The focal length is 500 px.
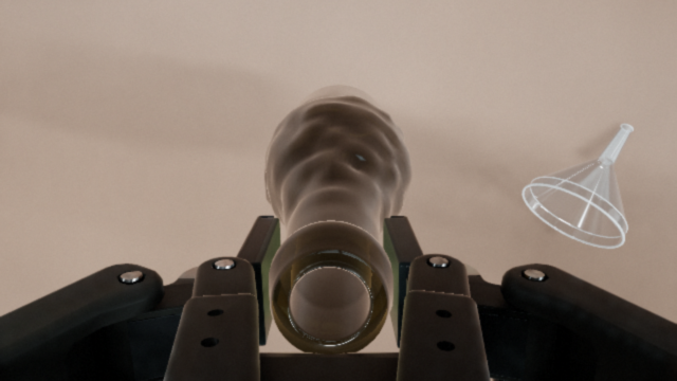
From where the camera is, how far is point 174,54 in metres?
0.478

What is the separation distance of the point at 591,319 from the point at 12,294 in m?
0.609

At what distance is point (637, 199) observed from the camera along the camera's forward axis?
0.520 meters

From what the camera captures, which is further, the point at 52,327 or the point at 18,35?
the point at 18,35

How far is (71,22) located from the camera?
1.540 ft

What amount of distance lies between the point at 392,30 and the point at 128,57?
252 mm

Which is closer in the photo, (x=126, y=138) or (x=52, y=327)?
(x=52, y=327)

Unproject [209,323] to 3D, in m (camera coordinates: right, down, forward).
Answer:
(-0.019, 0.020, 0.074)

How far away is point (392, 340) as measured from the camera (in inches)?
22.05

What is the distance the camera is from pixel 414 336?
0.072 meters

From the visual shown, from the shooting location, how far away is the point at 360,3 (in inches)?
18.40

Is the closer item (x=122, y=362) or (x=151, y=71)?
(x=122, y=362)

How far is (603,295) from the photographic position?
0.302 ft

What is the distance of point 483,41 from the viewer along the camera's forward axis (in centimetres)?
47.7

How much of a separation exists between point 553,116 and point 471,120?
8.2cm

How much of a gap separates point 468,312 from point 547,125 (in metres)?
0.468

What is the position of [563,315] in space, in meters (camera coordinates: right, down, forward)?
(0.041, 0.023, 0.091)

